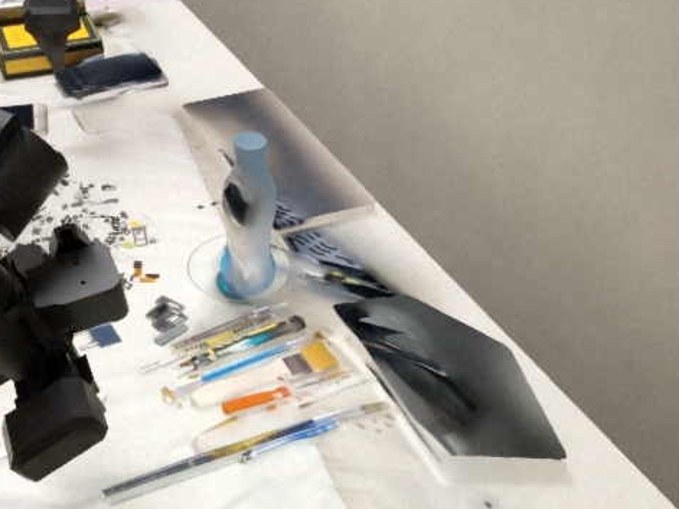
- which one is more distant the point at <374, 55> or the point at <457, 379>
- the point at <374, 55>
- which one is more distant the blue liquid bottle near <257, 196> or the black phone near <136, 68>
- the black phone
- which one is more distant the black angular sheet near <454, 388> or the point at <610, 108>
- the point at <610, 108>
